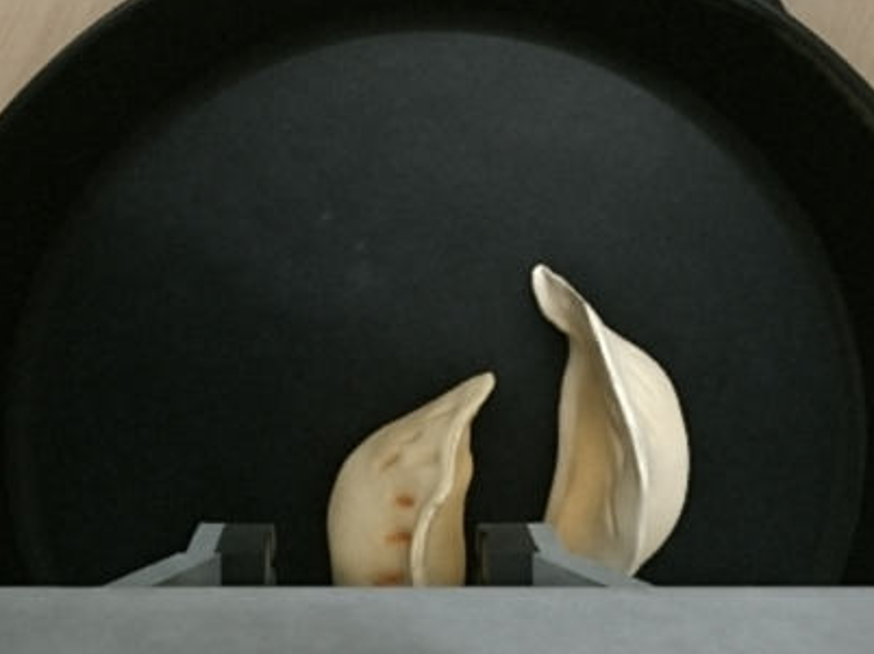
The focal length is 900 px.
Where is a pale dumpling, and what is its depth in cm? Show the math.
Position in the image: (612, 439)
Edge pixels: (559, 422), (680, 417)
Apparent size = sqrt((680 - 559)^2 + (422 - 417)^2) = 121 px
True size: about 2.5 cm
Distance = focal length * true size / apparent size = 900 * 2.5 / 121 = 18.6 cm
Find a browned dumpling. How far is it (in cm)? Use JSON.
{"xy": [418, 472], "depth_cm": 17.6}
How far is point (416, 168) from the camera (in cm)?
19.7
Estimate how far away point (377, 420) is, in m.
0.198
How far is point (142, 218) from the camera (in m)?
0.197
